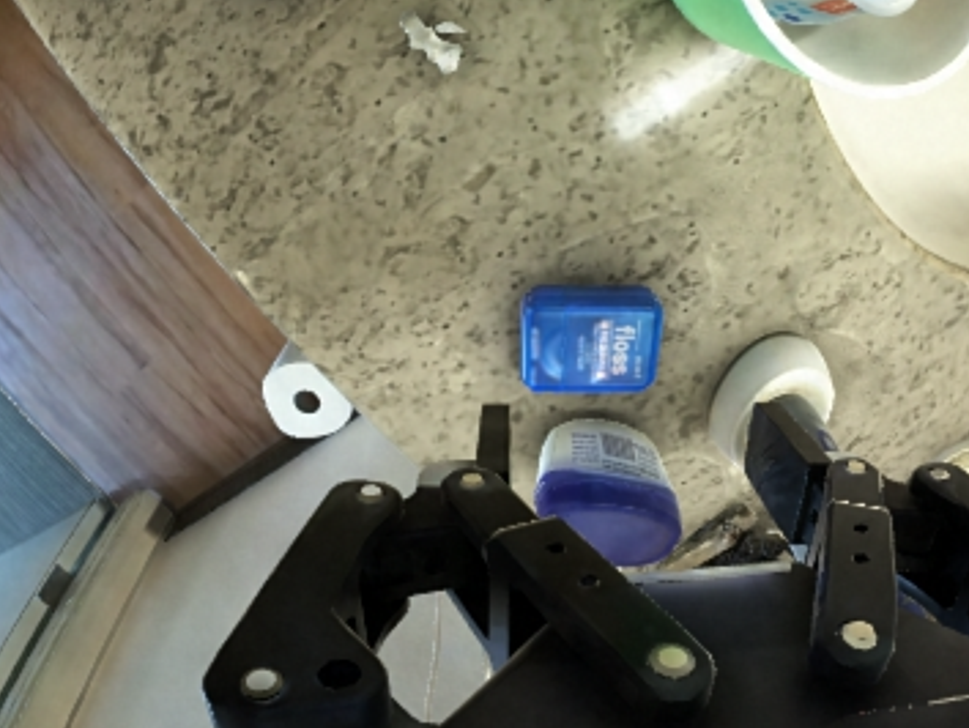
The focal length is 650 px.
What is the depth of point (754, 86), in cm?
21.3
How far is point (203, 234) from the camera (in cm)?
23.5
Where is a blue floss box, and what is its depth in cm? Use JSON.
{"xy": [576, 327], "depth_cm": 23.3}
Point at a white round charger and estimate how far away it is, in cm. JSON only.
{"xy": [732, 411], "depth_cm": 24.6}
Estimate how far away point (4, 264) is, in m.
1.155
